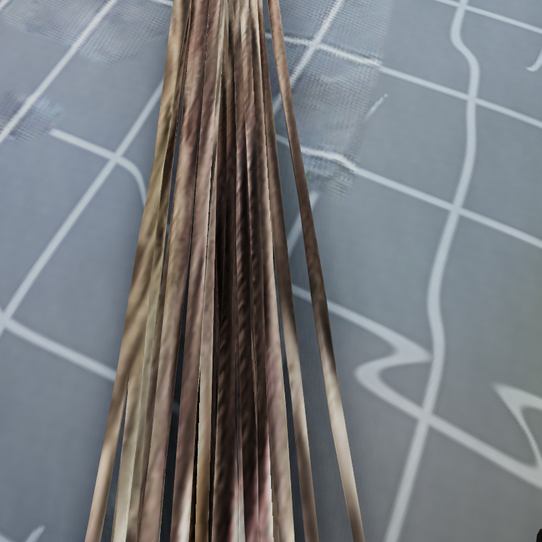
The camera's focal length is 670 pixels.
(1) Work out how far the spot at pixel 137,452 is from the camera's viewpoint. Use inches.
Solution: It's 6.3 inches away.
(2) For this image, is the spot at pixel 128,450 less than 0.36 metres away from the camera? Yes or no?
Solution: yes
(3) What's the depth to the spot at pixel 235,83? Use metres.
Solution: Estimated at 0.214 metres.
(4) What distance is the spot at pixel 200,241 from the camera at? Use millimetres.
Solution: About 182 millimetres.
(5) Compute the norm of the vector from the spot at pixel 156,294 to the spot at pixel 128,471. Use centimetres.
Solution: Best guess: 4.8 centimetres.
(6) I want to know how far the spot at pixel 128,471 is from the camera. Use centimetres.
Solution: It's about 15.2 centimetres away.
